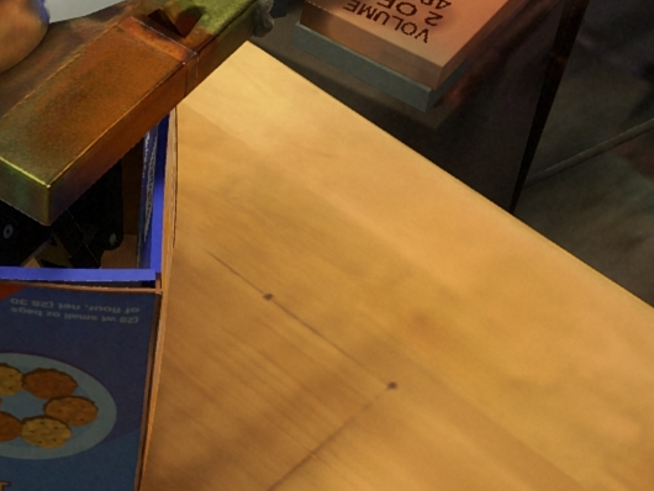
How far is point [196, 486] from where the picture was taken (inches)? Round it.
34 inches.
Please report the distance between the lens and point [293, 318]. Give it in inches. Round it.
37 inches.
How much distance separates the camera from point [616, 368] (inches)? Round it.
37 inches.
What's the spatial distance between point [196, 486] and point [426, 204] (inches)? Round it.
10 inches.
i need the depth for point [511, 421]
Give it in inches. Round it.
36 inches.
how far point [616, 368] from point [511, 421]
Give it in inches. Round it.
3 inches.
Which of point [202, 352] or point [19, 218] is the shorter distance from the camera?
Point [19, 218].
